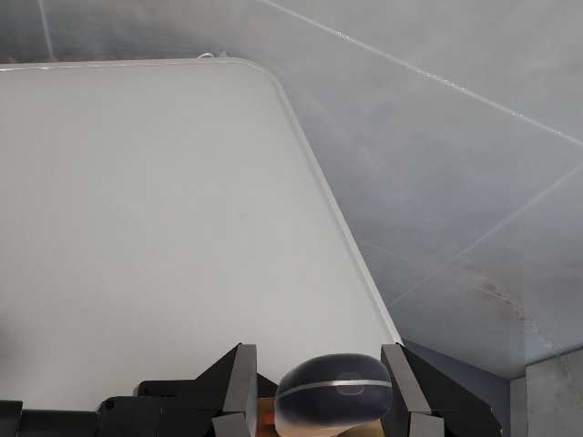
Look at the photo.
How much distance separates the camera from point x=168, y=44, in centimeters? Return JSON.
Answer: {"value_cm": 67.2}
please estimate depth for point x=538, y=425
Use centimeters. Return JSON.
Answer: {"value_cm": 107.2}
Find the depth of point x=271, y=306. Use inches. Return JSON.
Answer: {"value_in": 17.7}
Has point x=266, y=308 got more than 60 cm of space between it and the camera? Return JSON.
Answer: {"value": false}
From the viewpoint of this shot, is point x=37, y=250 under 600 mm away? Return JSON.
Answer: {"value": true}
